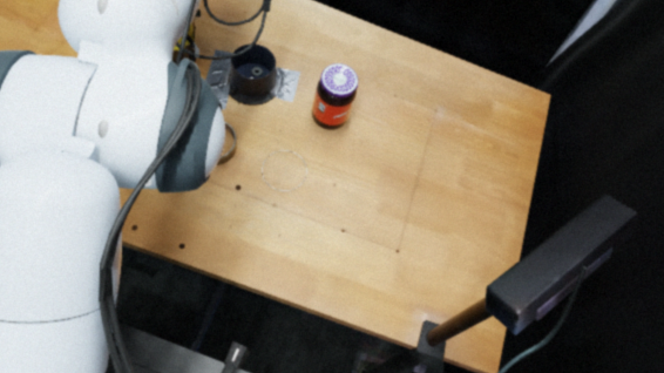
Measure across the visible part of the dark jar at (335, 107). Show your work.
Actual size ~ 6.9 cm
Edges: (313, 101), (350, 112)
Apparent size = sqrt((350 - 313)**2 + (112 - 101)**2) = 39 px
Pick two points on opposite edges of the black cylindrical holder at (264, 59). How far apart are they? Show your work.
Actual size ~ 7.9 cm
Edges: (231, 73), (275, 76)
Apparent size = sqrt((275 - 231)**2 + (76 - 73)**2) = 44 px
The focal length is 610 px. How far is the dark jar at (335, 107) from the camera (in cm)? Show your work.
Depth = focal length * actual size / apparent size = 610 * 6.9 / 39 = 107.9 cm
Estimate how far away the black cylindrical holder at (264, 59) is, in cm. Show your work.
Depth = focal length * actual size / apparent size = 610 * 7.9 / 44 = 109.5 cm
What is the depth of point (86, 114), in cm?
49.8
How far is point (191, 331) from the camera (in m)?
1.715
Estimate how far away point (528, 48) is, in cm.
159.9
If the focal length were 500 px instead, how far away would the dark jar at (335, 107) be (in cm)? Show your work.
Depth = focal length * actual size / apparent size = 500 * 6.9 / 39 = 88.5 cm
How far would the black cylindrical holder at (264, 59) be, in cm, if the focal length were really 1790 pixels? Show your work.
Depth = focal length * actual size / apparent size = 1790 * 7.9 / 44 = 321.4 cm
